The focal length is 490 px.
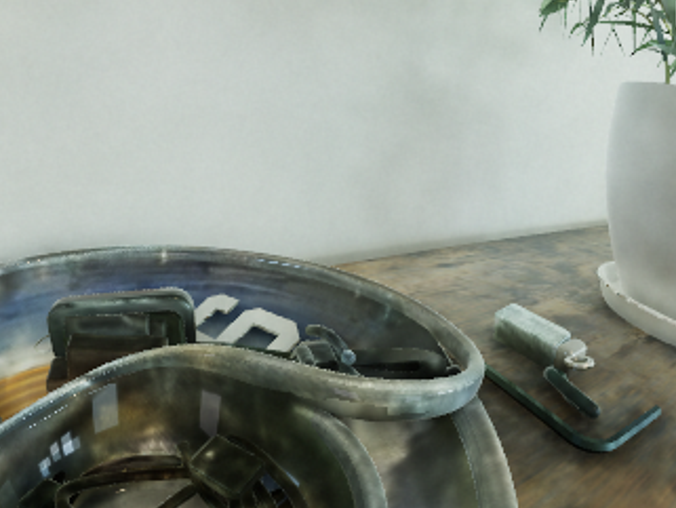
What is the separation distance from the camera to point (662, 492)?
0.153 metres

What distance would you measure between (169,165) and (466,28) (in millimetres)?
298

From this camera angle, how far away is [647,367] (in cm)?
25.2

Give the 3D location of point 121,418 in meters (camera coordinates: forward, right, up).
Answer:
(0.122, -0.061, -0.047)

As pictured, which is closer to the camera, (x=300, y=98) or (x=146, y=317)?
(x=146, y=317)

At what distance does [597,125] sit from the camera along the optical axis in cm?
58.4

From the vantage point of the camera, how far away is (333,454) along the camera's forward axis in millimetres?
113

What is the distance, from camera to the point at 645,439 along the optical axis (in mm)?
186

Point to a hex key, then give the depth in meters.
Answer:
[540, 409], 0.197 meters

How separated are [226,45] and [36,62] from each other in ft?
0.393

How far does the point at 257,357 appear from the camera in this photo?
127 mm

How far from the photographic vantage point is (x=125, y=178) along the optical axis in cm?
27.7

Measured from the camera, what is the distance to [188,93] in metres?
0.287

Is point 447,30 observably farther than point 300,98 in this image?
Yes

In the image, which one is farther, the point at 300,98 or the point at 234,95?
the point at 300,98

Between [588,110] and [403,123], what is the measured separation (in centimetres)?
33.4

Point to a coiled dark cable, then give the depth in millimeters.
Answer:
[241,485], 111 millimeters

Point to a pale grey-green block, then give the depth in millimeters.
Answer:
(529, 338), 247 millimeters

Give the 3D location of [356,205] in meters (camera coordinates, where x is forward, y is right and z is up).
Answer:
(0.385, 0.016, 0.038)

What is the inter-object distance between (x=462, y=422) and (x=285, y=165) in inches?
9.48
